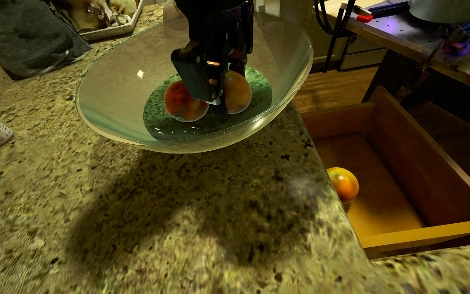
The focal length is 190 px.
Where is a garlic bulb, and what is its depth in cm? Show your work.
Pixel: (114, 19)
Endpoints: (109, 20), (129, 16)
Size in the image = sqrt((129 - 109)**2 + (20 - 16)**2) = 20 px
Actual size ~ 5.9 cm
Distance from the camera = focal length * actual size / size in the image = 190 * 5.9 / 20 = 56.0 cm
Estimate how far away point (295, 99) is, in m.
1.651
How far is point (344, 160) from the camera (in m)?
0.422
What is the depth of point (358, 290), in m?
0.164
